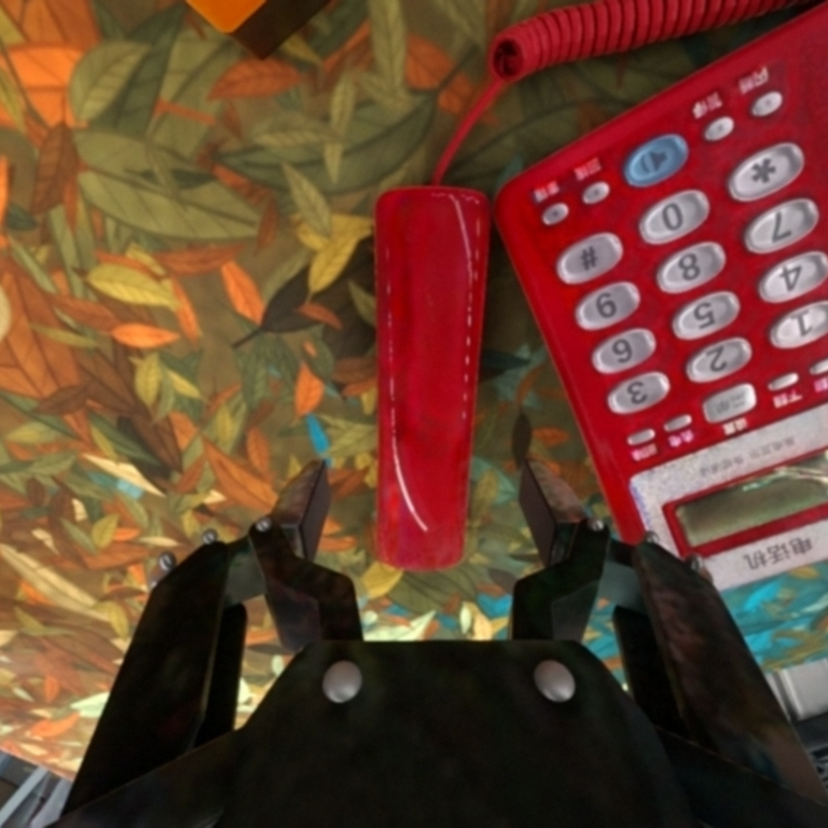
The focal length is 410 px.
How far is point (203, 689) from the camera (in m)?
0.074
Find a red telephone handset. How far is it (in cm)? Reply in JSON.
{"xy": [424, 443], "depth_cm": 17.9}
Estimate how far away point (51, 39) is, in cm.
15.3
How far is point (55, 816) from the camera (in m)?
0.830
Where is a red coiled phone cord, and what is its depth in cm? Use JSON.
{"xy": [535, 32], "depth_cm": 13.5}
